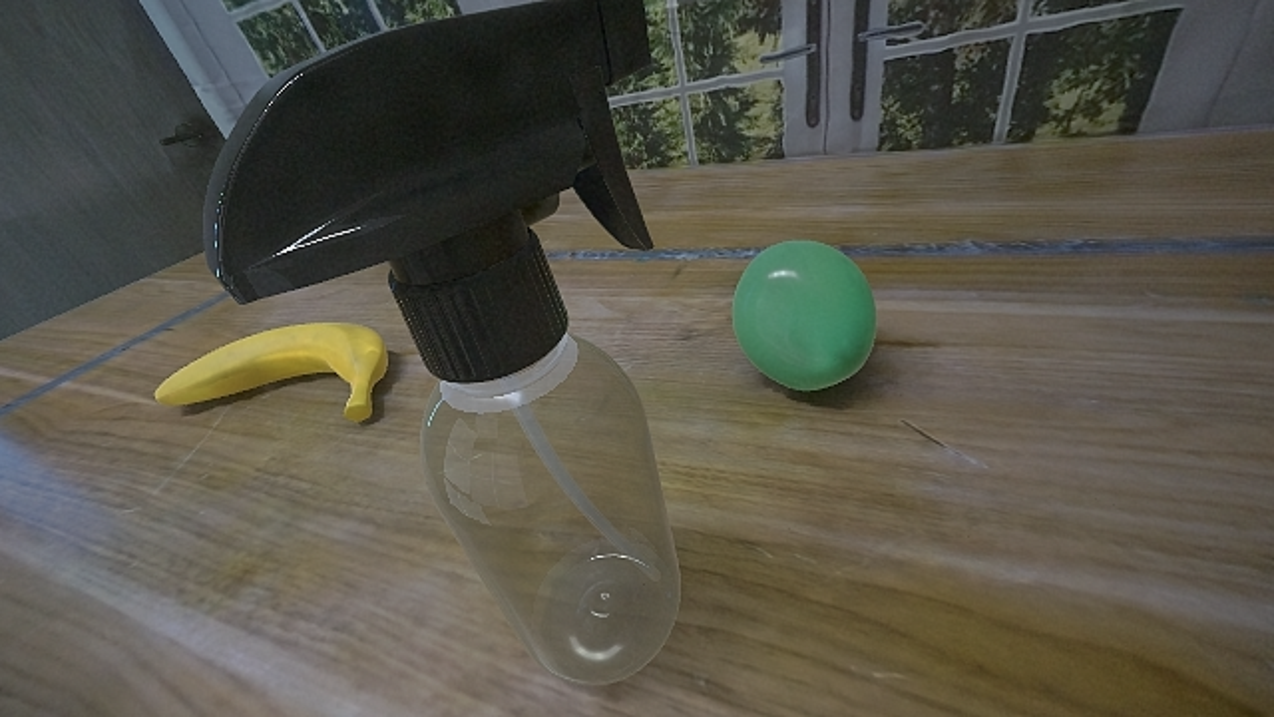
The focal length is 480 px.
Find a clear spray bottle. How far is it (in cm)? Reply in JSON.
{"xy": [552, 520], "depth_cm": 10.2}
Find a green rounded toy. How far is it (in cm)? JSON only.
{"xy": [791, 287], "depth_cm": 22.3}
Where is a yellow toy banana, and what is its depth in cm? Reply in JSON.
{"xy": [369, 365], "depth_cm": 31.1}
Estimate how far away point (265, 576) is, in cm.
21.5
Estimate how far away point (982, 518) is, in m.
0.18
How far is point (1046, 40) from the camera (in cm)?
46.1
